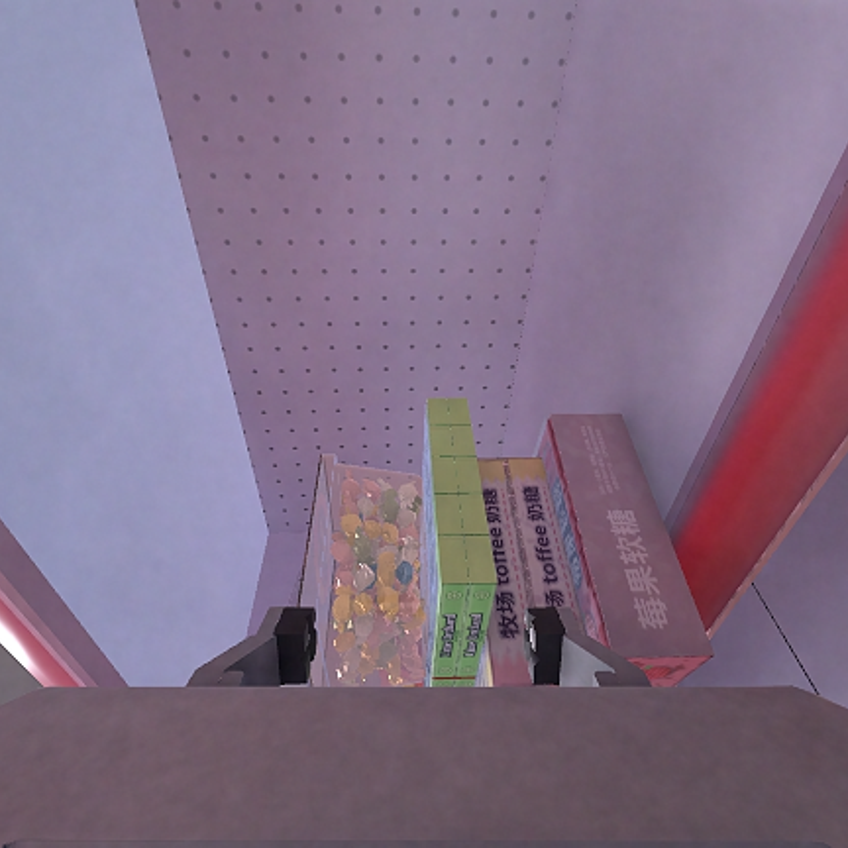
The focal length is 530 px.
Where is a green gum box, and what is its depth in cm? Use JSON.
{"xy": [462, 633], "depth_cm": 20.9}
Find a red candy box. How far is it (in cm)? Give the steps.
Location: (619, 582)
Opposite edges: (569, 567), (665, 530)
Span in pixels = √((665 − 569)² + (567 − 530)²) = 103 px
Real span ≈ 4.5 cm
Depth = focal length × real span ÷ span in pixels = 530 × 4.5 ÷ 103 = 23.2 cm
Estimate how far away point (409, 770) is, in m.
0.104
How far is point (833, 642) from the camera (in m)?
0.512
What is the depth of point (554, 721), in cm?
11.6
